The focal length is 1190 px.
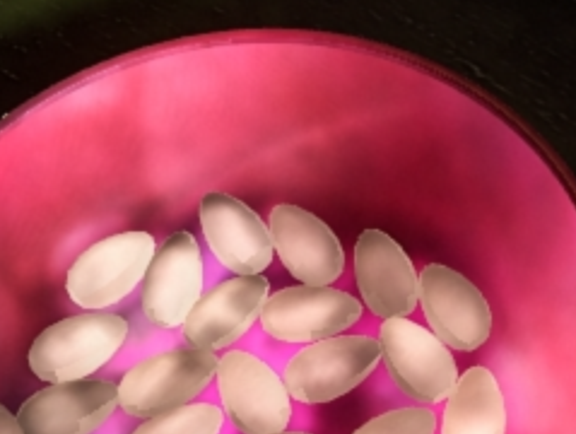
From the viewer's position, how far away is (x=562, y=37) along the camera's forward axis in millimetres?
265

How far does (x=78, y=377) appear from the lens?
0.224m

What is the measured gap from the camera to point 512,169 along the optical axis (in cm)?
21.2

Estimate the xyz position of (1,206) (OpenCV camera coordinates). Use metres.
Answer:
(-0.052, -0.002, 0.224)

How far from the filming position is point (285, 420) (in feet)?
0.710

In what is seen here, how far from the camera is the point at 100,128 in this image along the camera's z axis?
0.229m

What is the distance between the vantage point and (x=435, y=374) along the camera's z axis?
8.40 inches

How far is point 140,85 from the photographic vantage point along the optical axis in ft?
0.743

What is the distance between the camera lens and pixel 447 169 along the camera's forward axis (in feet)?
0.739

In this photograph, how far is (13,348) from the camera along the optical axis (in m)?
0.228

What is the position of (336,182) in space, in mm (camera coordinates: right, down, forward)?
(10, -7, 238)

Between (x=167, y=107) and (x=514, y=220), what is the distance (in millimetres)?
70

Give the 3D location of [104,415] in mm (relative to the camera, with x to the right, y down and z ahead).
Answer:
(-33, 36, 222)
